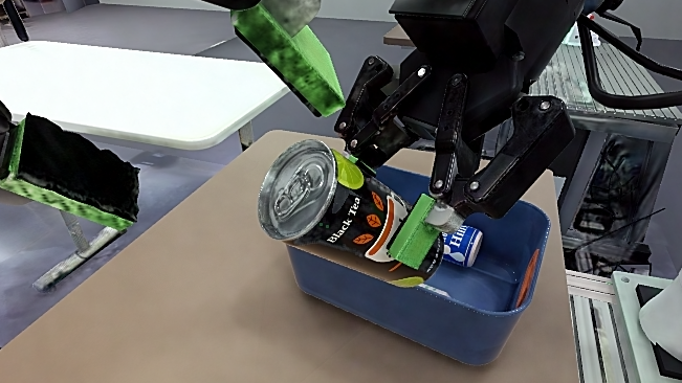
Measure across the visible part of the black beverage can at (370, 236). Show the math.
True size ≈ 12.0 cm
Endpoints: (268, 171), (432, 276)
Size in pixels = √((432 − 268)² + (276 − 171)²) = 195 px
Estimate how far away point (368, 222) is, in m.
0.194
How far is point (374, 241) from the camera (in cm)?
20.3
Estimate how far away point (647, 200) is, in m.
1.494
